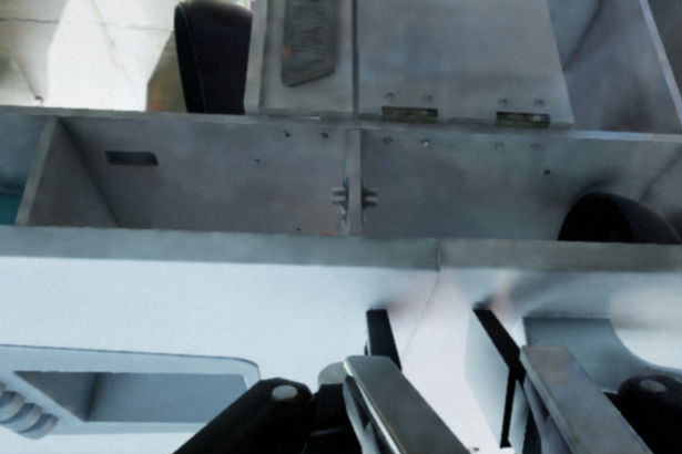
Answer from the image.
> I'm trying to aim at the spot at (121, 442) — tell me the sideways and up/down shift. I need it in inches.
Left: 5.7 inches / down: 4.9 inches
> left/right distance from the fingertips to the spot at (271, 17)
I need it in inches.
Left: 2.8 inches
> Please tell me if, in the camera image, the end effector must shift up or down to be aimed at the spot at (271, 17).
Up
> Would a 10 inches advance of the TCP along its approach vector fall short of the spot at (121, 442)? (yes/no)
No
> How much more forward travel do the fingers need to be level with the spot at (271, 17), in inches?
16.4 inches
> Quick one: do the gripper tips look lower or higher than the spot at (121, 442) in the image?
Higher
